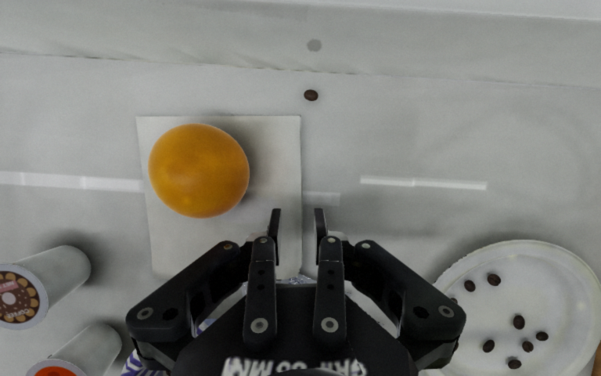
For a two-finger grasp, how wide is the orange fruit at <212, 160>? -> Around 2.4 inches.
